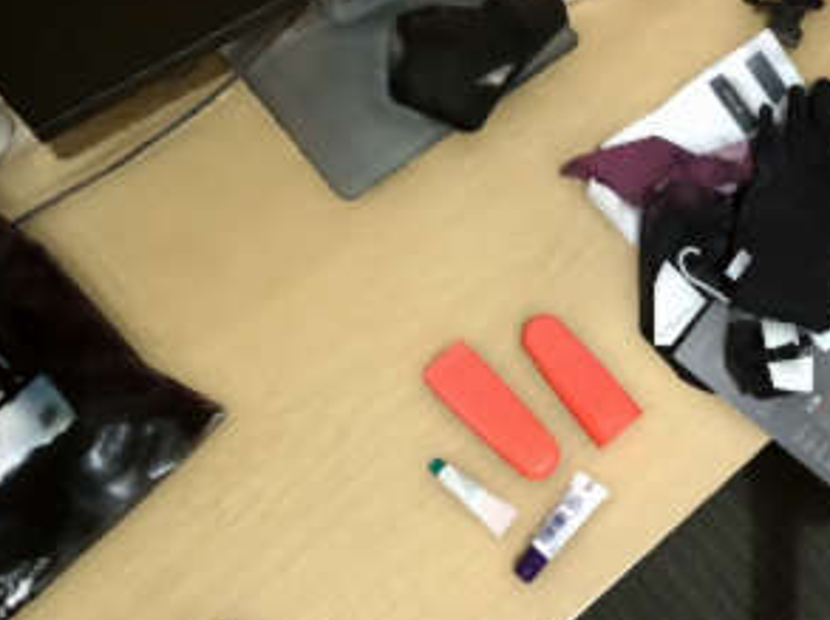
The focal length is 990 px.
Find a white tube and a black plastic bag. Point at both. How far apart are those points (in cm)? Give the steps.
White tube: at (562, 527), depth ≈ 68.2 cm
Black plastic bag: at (43, 445), depth ≈ 68.7 cm
Difference in the image plane ≈ 36.4 cm
Depth difference = 68.7 − 68.2 = 0.5 cm
Distance = √(difference in the image plane² + depth difference²) = √(36.4² + 0.5²) = 36.4 cm
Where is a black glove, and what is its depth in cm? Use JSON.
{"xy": [814, 174], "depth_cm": 77.7}
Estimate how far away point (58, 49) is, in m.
0.583
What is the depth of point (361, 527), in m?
0.695
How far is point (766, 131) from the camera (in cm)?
80.6
